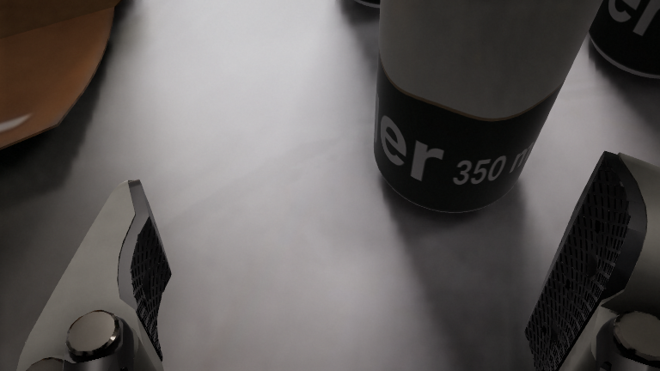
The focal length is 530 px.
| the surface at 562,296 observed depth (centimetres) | 11.1 |
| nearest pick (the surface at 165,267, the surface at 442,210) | surface at 165,267 |
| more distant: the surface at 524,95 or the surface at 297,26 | surface at 297,26 |
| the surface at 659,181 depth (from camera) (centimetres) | 8.7 |
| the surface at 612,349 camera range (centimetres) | 7.3 |
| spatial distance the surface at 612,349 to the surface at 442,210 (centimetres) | 11.6 |
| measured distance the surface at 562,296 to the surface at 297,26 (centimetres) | 18.9 |
